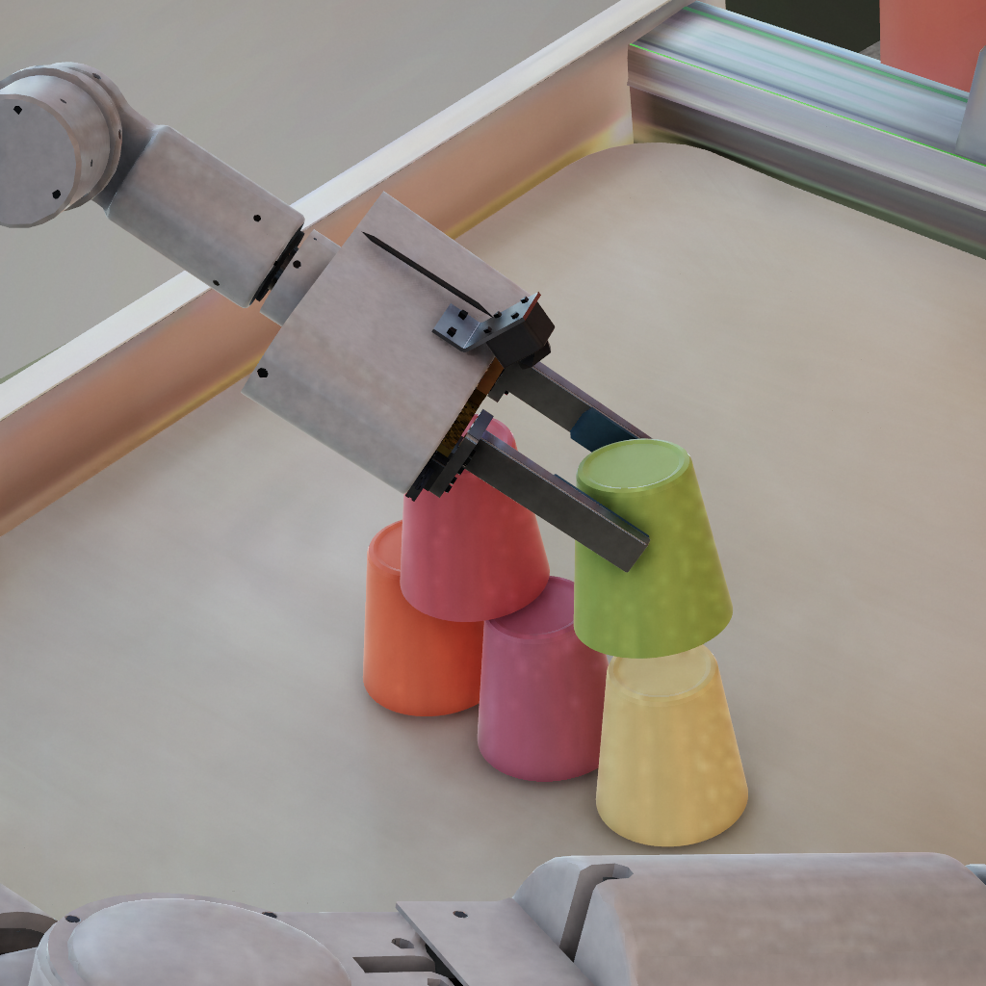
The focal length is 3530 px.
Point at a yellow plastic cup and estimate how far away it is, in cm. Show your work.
Pixel: (664, 783)
Edge pixels: (599, 757), (735, 739)
Size in the image = sqrt((735 - 599)^2 + (757 - 739)^2) = 137 px
Real size: about 6.7 cm
Distance from the camera = focal length * real size / size in the image = 3530 * 6.7 / 137 = 172.6 cm
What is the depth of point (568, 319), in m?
2.12
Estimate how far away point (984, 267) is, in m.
2.13
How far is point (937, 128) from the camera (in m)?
2.17
